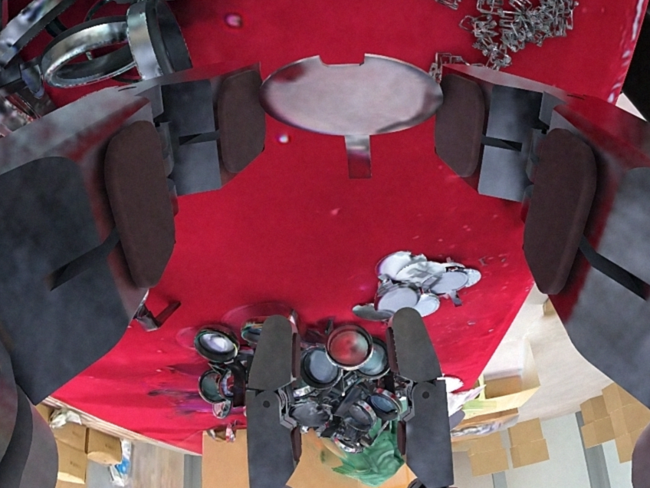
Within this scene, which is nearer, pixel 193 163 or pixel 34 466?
pixel 34 466

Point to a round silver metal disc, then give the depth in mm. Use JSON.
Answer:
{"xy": [289, 97], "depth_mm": 124}

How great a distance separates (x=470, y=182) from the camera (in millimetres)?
116

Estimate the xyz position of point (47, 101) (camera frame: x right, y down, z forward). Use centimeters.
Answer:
(-21.3, -10.7, 24.4)

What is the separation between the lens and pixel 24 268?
0.046 metres

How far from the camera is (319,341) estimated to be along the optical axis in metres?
0.557

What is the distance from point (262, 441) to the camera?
9.59 inches

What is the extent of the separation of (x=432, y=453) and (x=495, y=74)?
22.8 cm

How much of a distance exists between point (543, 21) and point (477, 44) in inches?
1.95

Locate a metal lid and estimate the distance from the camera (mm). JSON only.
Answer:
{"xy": [398, 291], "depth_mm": 479}

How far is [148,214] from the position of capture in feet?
0.231

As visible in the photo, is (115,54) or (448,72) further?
(115,54)

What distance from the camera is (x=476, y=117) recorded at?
0.103 meters

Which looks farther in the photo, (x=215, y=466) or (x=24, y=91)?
(x=215, y=466)

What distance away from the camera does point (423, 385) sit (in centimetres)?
24.9

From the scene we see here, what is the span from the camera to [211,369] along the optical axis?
71.2 cm

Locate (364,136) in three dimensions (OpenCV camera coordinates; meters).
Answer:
(0.016, -0.043, 0.159)

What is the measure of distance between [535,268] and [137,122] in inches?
3.21

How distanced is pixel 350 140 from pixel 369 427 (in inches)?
23.34
